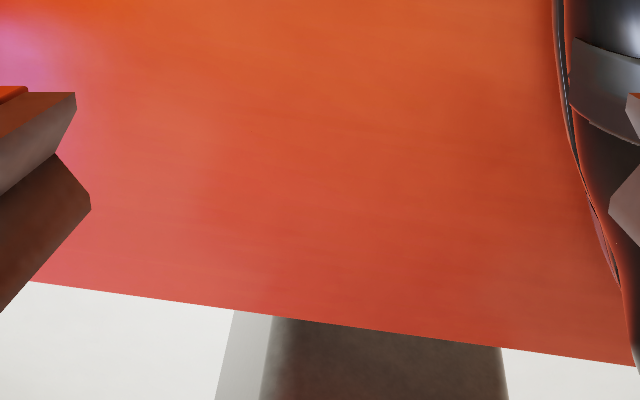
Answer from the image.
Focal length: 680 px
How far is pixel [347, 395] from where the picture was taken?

36.4 centimetres

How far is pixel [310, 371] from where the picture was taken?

36.5 centimetres

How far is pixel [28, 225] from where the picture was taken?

9.0 centimetres

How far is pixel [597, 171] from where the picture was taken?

20.9 centimetres

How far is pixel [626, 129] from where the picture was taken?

19.0 centimetres

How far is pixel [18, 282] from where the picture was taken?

8.4 centimetres

